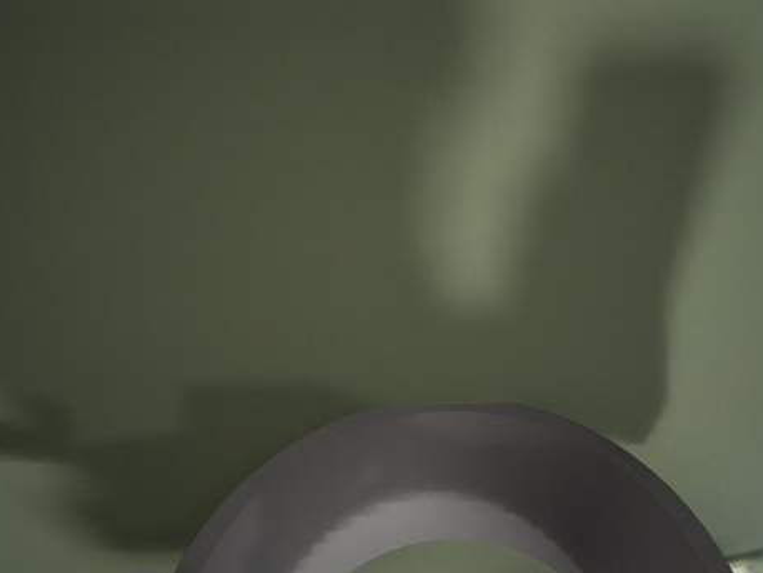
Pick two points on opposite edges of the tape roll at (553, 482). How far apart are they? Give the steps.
Actual size ~ 7.9 cm
Edges: (198, 534), (709, 534)
Apparent size = 709 - 198 = 511 px
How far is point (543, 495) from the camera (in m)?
0.124
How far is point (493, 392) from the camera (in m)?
0.113
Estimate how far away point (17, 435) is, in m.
0.114
